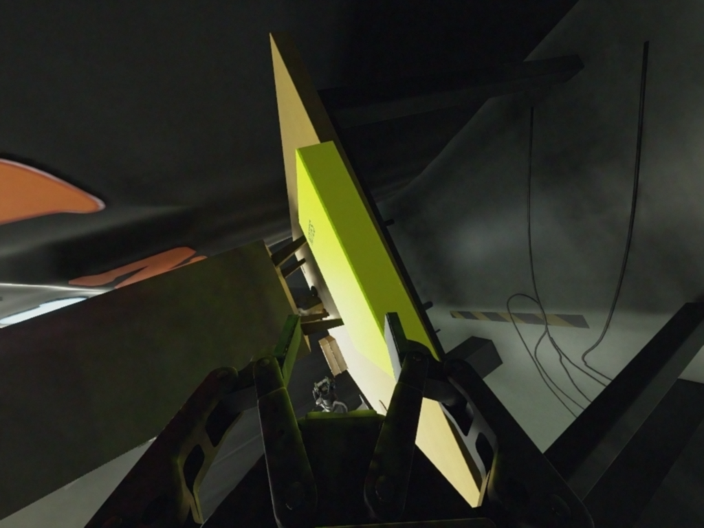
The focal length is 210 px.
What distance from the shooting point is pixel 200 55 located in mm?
285

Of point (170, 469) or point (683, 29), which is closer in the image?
point (170, 469)

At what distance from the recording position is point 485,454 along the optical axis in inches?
3.37

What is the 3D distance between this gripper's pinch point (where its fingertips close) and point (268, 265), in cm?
42.6

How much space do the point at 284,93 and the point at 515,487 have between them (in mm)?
415

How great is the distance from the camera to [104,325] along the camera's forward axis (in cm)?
42.9

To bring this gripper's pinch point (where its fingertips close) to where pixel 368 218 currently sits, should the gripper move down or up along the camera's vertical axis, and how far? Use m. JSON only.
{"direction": "up", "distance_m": 0.088}

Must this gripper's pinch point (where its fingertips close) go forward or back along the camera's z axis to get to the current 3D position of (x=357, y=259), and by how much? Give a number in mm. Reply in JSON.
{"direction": "forward", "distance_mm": 29}

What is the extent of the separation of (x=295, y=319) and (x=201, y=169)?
0.517 m

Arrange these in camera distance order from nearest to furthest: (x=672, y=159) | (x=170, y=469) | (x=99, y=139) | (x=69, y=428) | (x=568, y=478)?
(x=170, y=469) → (x=568, y=478) → (x=99, y=139) → (x=69, y=428) → (x=672, y=159)

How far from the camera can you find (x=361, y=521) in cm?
5.8

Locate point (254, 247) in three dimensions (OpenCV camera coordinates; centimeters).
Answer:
(-25.2, -4.3, 52.8)

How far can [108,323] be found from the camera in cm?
43.1

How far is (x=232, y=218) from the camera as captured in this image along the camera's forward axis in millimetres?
729

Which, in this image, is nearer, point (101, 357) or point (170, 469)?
point (170, 469)

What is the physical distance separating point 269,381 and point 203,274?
50.5cm

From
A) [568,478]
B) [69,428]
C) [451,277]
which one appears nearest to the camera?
[568,478]

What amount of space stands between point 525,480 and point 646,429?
856 mm

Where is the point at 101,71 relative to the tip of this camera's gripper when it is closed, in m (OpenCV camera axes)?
(-0.310, -0.287, 0.101)

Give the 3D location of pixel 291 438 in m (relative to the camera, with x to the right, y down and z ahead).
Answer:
(-0.021, 0.061, 0.072)

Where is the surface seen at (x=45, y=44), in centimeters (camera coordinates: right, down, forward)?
(-33.3, -23.8, 22.3)

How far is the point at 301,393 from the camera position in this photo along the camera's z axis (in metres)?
1.643

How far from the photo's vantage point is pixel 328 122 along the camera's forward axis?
0.822 ft

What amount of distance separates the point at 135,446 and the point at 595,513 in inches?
36.35

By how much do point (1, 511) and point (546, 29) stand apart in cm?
149.6

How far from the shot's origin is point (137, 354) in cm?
43.4
